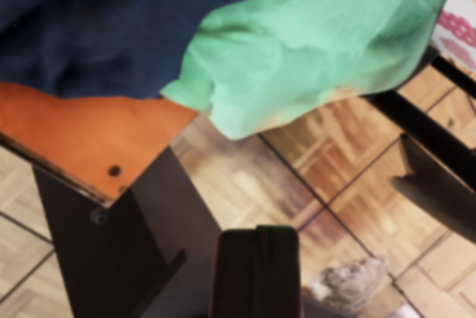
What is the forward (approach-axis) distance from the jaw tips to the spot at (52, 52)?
Approximately 18 centimetres
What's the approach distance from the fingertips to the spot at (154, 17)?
Approximately 19 centimetres
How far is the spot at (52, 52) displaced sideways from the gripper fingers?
Left by 10 centimetres
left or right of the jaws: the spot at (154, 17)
Left
